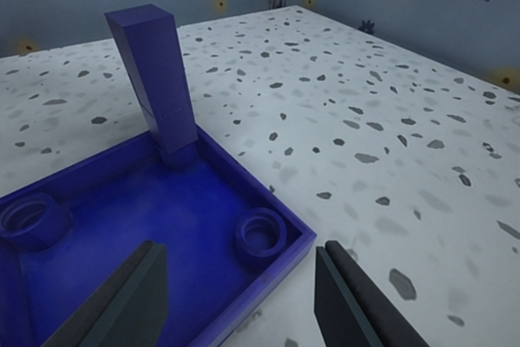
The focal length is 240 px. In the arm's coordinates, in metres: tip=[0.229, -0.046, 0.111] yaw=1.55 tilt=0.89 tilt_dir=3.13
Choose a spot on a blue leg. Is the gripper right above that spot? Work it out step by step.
Blue leg: pixel (171, 110)
Spot straight below the gripper: (243, 330)
Offset right in the image ≈ -0.053 m
Offset up in the image ≈ 0.119 m
Image right, in the arm's axes = (cos(yaw), sin(yaw)) = (cos(1.55), sin(1.55)) = (0.021, 1.000)
Image up, in the arm's axes = (-sin(yaw), cos(yaw)) = (-1.000, 0.021)
Move = offset right × image right + offset up × image up = -0.053 × (0.021, 1.000) + 0.119 × (-1.000, 0.021) = (-0.120, -0.051) m
New position = tip + move = (0.229, -0.046) + (-0.120, -0.051) = (0.109, -0.097) m
Distance to move = √((-0.120)² + (-0.051)²) = 0.130 m
Lined up (within 0.02 m)? 0.130 ≥ 0.02, so no
